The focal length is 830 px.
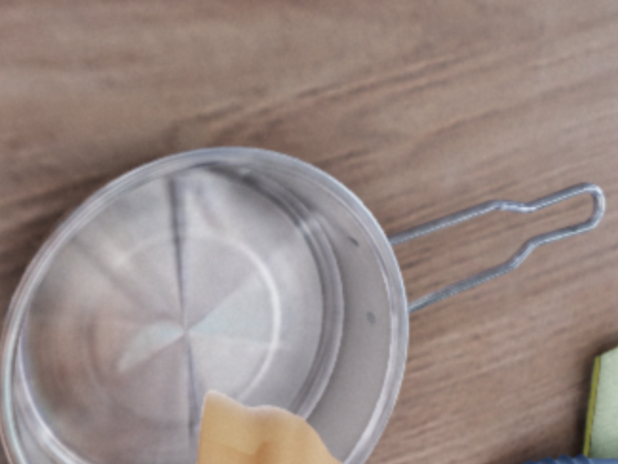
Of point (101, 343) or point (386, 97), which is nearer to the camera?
point (101, 343)

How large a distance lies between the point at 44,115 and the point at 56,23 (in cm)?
2.0

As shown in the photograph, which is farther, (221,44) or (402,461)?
(402,461)

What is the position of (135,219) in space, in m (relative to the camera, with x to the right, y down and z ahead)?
(-0.042, -0.003, 0.198)

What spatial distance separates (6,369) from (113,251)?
0.044m

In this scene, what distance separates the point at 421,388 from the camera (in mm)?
251

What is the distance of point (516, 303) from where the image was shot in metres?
0.262

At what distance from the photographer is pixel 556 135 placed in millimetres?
256

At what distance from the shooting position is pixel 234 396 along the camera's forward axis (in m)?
0.221

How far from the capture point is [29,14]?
0.587ft

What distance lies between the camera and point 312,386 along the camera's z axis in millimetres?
231

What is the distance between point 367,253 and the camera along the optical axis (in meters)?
0.204

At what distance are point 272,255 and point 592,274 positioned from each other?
4.63 inches

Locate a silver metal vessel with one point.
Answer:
[196,255]

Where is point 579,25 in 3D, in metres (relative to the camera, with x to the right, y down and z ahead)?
(0.080, -0.062, 0.252)

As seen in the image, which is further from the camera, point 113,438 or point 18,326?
point 113,438

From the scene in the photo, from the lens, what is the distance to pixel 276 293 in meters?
0.221

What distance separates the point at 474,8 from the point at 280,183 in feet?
0.254
